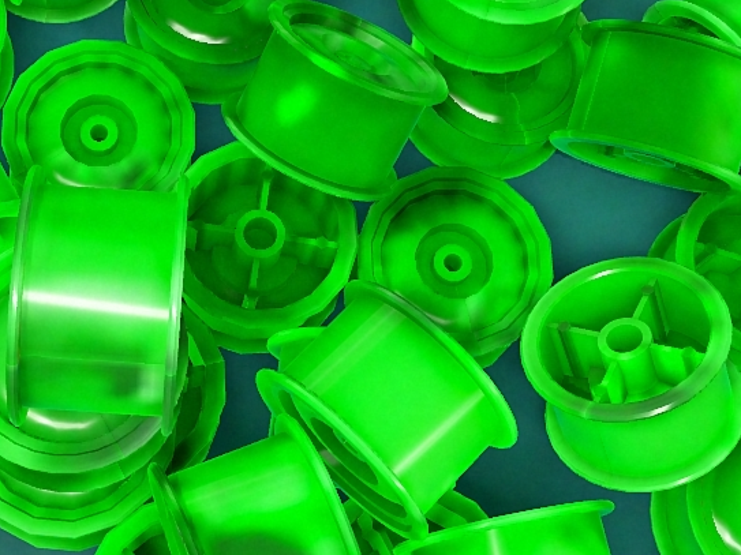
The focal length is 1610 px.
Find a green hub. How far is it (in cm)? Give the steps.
Position in the image: (79, 329)
Opposite edges: (87, 411), (102, 188)
Size in pixels = √((102 - 87)² + (411 - 188)²) = 224 px
Physical size ≈ 2.8 cm
Distance from the camera = focal length × physical size / size in pixels = 1610 × 2.8 / 224 = 20.1 cm
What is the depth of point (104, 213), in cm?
20.1
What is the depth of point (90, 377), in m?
0.198
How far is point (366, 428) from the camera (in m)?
0.222
